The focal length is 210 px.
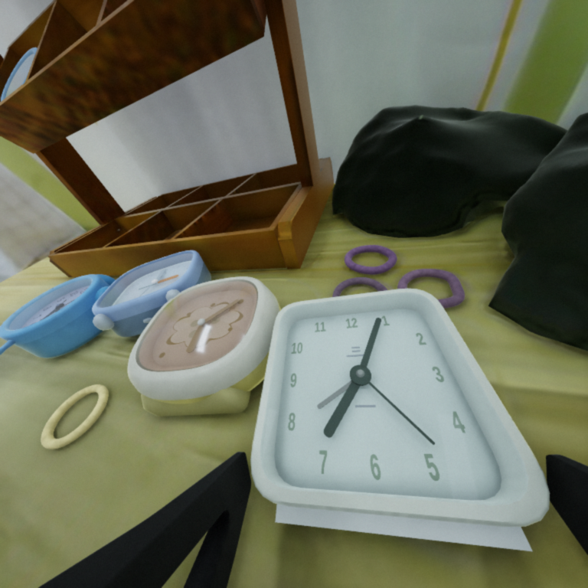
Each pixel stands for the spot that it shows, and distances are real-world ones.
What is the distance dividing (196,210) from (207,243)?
165 millimetres

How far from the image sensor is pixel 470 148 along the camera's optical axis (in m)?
0.196

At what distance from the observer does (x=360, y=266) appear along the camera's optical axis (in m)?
0.180

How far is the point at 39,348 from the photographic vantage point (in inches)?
7.39

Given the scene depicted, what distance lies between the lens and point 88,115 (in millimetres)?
249

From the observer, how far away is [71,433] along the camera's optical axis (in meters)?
0.131

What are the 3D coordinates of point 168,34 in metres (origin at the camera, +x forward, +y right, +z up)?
(0.173, -0.103, 0.215)

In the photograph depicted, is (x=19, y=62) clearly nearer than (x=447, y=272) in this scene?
No

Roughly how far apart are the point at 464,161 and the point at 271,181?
0.313m

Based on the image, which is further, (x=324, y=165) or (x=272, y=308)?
(x=324, y=165)

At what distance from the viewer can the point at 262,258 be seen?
217 millimetres

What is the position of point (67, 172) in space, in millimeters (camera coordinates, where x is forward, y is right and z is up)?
(351, -380, 204)

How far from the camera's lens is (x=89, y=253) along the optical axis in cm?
29.4

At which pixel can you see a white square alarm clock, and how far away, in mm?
[346, 458], 67 mm

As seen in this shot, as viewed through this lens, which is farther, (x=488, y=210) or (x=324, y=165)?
(x=324, y=165)

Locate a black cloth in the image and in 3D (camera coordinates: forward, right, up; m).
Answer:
(442, 158), at (0.185, 0.132, 0.120)

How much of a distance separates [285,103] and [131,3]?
0.421 ft

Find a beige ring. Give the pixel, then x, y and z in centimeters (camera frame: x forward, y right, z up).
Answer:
[53, 442], at (13.0, -15.0, -9.2)

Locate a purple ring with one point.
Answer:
(457, 287)

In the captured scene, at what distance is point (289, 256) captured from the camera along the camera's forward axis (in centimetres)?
20.4

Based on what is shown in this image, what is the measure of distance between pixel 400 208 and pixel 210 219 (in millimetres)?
241
